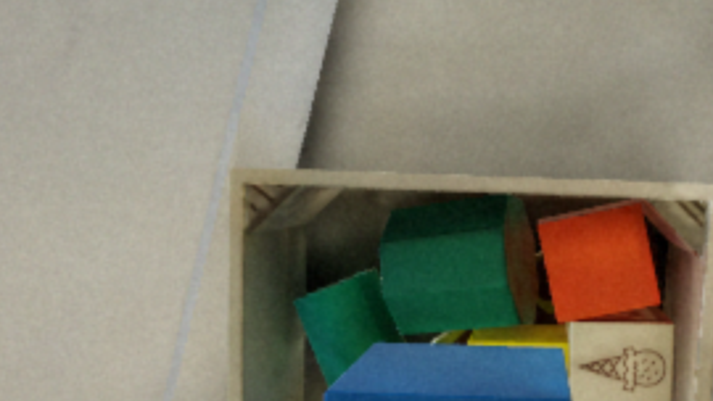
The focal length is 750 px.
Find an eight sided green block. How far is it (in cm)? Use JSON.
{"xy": [423, 262], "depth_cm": 21.6}
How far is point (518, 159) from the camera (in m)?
0.254
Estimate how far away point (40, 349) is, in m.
0.235
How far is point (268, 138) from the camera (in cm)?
24.6
